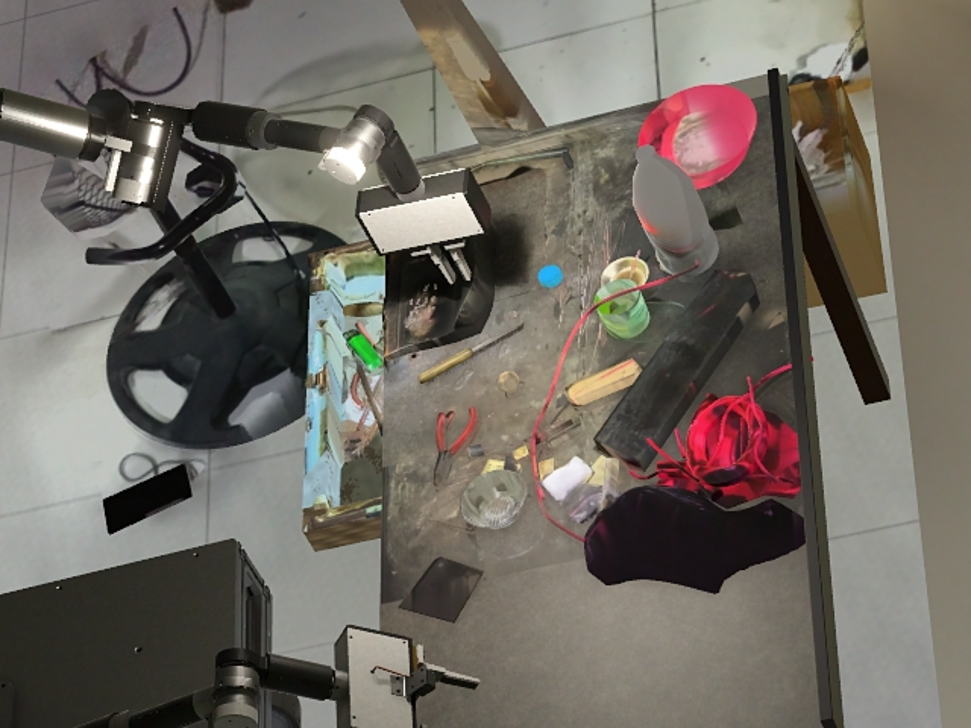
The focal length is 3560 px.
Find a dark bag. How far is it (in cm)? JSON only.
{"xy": [654, 531], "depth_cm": 433.6}
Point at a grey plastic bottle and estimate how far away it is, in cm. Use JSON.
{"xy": [674, 246], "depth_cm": 456.7}
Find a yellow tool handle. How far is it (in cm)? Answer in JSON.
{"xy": [431, 373], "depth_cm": 465.3}
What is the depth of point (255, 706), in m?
4.062
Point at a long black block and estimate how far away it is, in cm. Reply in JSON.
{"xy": [619, 434], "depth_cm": 446.4}
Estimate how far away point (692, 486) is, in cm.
440.1
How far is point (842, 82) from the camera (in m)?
5.431
